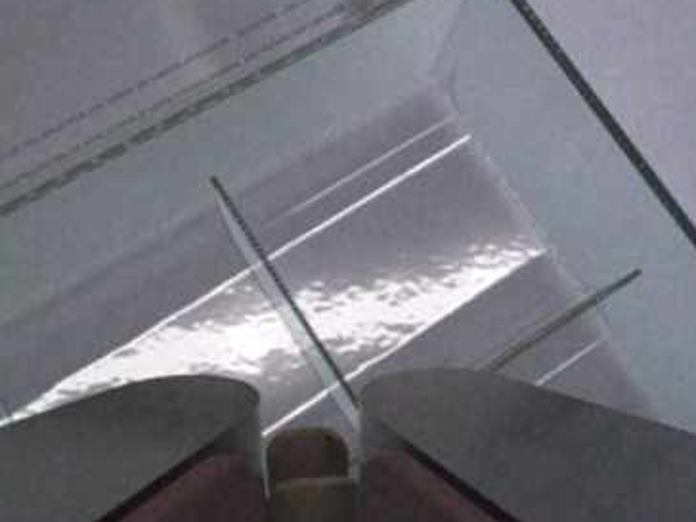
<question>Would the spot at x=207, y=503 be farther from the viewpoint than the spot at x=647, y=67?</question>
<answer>nope</answer>
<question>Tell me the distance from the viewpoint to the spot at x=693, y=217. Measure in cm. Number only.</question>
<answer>17.3</answer>
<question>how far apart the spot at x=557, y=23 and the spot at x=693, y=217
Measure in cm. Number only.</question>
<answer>5.6</answer>
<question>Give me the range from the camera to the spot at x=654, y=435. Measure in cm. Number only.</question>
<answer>7.3</answer>
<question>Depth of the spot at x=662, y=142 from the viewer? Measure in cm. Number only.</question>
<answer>17.7</answer>
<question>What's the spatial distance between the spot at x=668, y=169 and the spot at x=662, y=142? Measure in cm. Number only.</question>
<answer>0.7</answer>
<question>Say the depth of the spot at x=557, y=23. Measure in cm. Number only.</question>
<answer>18.3</answer>
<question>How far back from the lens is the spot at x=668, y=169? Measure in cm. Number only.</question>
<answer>17.5</answer>
